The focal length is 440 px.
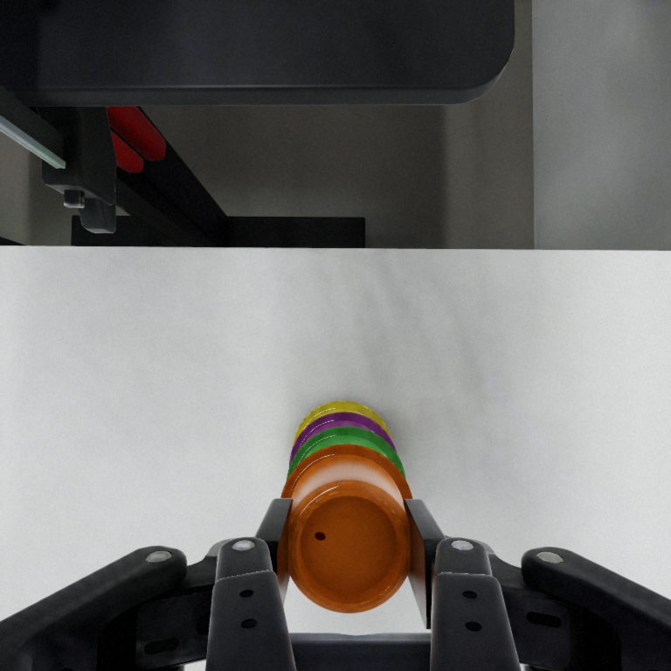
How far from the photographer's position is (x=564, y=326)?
11.21 inches

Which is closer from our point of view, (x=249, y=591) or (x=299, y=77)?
(x=249, y=591)

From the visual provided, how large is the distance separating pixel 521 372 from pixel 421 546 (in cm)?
19.6

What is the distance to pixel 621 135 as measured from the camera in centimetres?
62.9

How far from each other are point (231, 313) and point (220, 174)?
2.386ft

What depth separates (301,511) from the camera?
134 millimetres

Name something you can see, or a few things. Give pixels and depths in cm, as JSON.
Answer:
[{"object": "orange stacking cup", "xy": [333, 571], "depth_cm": 13.6}]

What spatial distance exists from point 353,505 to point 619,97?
0.755m

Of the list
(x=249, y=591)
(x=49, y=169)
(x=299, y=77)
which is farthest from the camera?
(x=49, y=169)

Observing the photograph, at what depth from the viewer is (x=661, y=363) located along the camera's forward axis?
283mm

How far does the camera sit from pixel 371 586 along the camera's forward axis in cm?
13.5

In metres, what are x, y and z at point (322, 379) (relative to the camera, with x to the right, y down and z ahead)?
(-0.008, 0.028, 0.284)

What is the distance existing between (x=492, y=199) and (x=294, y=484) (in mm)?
886

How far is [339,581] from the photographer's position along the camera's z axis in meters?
0.135

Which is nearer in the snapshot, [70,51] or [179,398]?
[70,51]

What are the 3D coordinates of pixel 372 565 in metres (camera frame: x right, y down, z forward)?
(0.011, 0.071, 0.136)

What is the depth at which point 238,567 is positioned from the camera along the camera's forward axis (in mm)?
93

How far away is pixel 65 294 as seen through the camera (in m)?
0.287
